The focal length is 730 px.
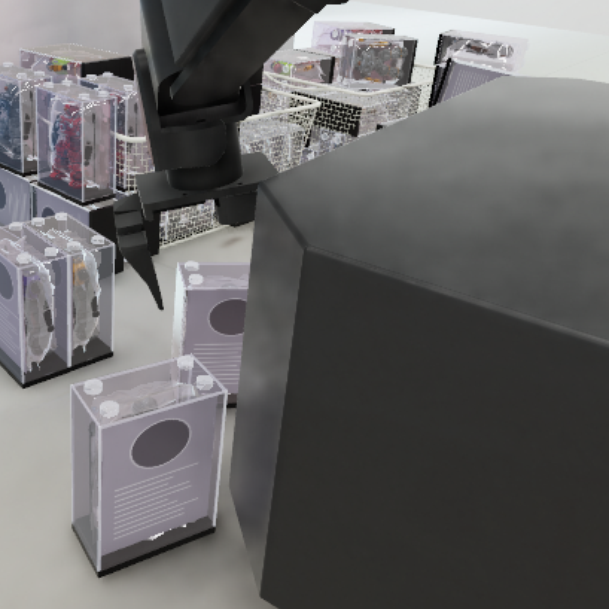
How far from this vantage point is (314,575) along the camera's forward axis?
0.385 meters

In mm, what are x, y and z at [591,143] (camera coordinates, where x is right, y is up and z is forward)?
(200, 114, 539)

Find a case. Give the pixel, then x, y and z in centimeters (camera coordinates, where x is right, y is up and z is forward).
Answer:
(166, 413), at (-8.2, -6.4, 42.9)

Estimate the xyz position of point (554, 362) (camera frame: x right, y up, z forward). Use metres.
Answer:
(0.089, -0.020, 0.284)

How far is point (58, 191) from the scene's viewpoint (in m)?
0.783

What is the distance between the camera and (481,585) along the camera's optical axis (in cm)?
33.7

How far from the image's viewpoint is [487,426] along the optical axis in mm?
307

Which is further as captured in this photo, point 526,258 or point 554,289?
point 526,258

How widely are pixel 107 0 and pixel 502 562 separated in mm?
884

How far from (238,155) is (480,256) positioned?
0.800 ft

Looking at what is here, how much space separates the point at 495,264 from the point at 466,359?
48 mm

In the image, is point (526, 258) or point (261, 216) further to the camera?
point (261, 216)

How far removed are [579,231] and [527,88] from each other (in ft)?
1.296

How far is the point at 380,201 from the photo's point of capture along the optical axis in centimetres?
37.9

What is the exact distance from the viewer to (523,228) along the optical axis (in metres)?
0.367

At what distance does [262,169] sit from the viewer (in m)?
0.538

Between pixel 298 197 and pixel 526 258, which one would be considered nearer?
pixel 526 258

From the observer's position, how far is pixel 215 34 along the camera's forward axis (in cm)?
36.2
